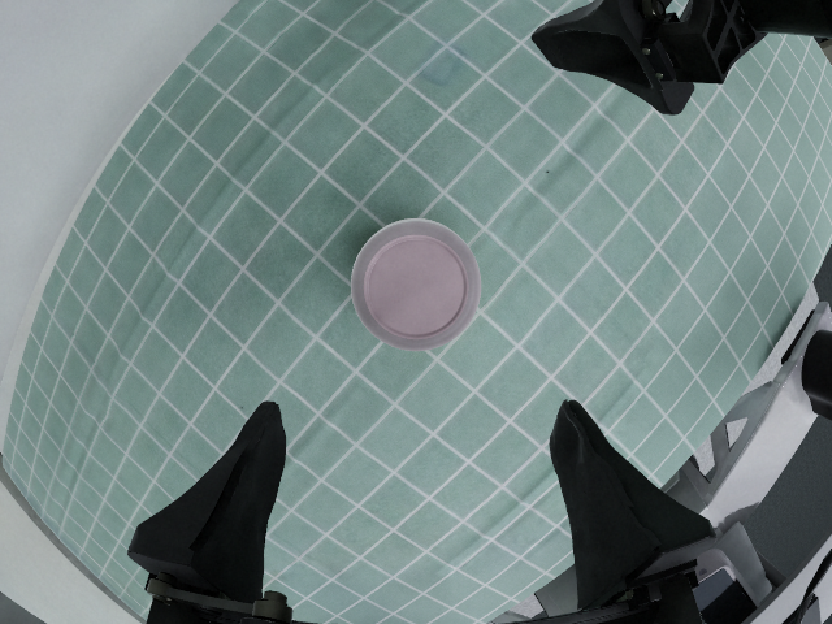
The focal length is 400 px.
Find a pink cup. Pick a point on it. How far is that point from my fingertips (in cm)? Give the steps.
Where the fingertips would meet: pixel (423, 421), depth ≈ 13.6 cm
Pink cup: pixel (402, 263), depth ≈ 16.5 cm
Forward = object depth - fingertip depth = 16.5 - 13.6 = 2.9 cm
Right of the fingertips ≈ -0.8 cm
Down from the fingertips ≈ -5.9 cm
Straight-line distance = √(forward² + right² + down²) = √(2.9² + (-0.8)² + (-5.9)²) = 6.6 cm
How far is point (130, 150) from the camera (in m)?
0.267
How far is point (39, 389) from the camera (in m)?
0.296
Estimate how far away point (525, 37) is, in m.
0.258
